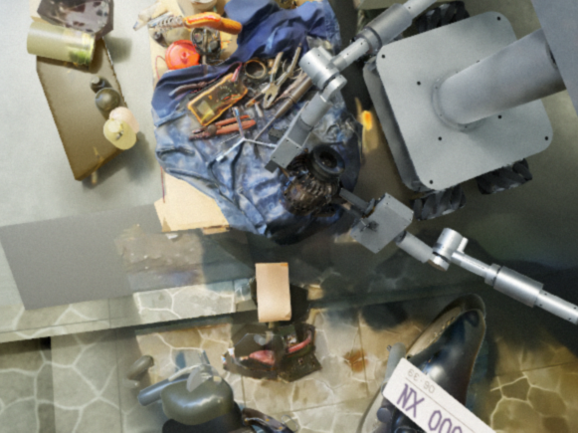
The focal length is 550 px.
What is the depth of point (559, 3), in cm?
111.0
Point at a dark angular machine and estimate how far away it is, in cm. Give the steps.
Location: (290, 338)
Edges: (229, 341), (315, 327)
Span in pixels = √((315 − 229)² + (341 − 327)²) = 87 px
Real span ≈ 30.0 cm
Depth = focal length × real span / span in pixels = 550 × 30.0 / 87 = 189.7 cm
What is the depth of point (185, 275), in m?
1.848
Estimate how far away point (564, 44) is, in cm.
113.4
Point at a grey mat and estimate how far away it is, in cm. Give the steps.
Location: (68, 263)
Edges: (10, 268), (245, 233)
Span in pixels = √((245 − 10)² + (268 − 233)²) = 238 px
Real span ≈ 76.0 cm
Depth = focal length × real span / span in pixels = 550 × 76.0 / 238 = 175.6 cm
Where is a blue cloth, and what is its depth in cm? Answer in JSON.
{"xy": [256, 5], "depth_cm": 143.3}
